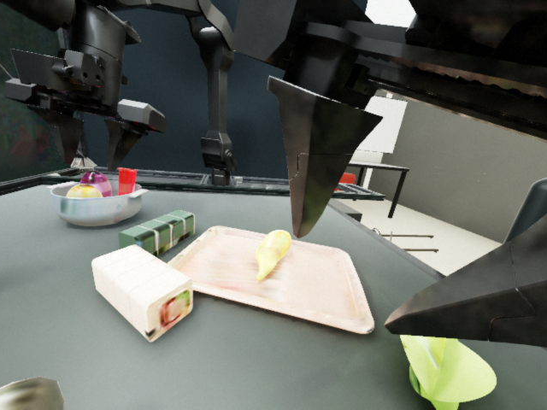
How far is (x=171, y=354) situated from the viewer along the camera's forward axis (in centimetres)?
14.2

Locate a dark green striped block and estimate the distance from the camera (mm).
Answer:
(149,241), 230 mm

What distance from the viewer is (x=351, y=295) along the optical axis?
226 mm

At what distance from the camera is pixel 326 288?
0.777ft

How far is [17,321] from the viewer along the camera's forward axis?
145 millimetres

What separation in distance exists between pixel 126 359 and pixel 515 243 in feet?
0.70

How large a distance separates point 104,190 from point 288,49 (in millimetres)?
397

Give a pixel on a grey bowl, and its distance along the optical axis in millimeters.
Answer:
(92, 213), 275 millimeters

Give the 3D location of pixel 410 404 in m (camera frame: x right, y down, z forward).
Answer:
(0.090, 0.132, 0.139)

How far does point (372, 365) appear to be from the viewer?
6.30 inches

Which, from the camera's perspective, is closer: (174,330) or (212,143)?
(174,330)

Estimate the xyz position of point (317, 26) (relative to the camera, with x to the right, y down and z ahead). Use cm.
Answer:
(1.4, -5.9, 6.7)

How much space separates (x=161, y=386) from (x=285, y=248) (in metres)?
0.18

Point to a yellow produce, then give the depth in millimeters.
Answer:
(282, 241), 267 millimeters

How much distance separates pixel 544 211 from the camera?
463 millimetres

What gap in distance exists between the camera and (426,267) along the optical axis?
31.9 centimetres

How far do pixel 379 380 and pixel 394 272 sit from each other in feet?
0.57

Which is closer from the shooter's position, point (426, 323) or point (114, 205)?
point (426, 323)

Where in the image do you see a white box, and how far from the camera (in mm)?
[152, 298], 142 mm

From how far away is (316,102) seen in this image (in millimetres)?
67
